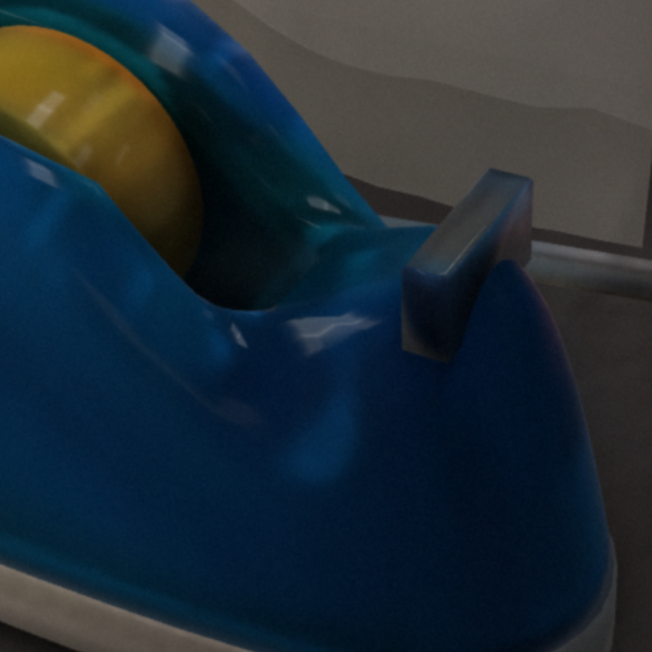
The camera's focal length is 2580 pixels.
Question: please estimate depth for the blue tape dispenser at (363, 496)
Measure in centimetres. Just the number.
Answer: 27.6

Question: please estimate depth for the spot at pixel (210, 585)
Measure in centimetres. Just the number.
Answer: 28.7

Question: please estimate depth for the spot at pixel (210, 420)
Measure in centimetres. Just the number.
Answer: 27.8

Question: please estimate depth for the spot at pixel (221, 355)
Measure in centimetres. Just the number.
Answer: 27.8

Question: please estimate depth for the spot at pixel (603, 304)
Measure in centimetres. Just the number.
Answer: 36.0

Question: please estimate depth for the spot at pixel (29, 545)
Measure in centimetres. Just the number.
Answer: 29.8

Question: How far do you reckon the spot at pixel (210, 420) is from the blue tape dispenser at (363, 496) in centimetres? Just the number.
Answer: 1.8

